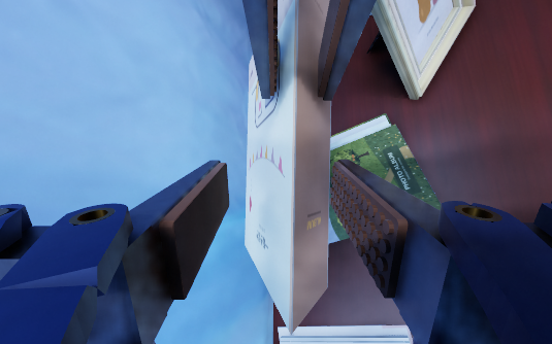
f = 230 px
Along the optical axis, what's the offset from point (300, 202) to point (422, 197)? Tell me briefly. Roughly 17.4 centimetres farther from the camera.
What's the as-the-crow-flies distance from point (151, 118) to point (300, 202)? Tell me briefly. 14.1 centimetres or so.
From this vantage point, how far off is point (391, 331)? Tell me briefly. 28.1 centimetres, roughly.
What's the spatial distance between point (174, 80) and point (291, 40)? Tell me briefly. About 14.0 centimetres.
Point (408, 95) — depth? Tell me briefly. It's about 34.2 centimetres away.
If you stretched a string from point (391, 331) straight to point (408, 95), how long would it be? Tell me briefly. Just about 32.6 centimetres.
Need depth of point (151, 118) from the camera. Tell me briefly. I'd estimate 17.4 centimetres.
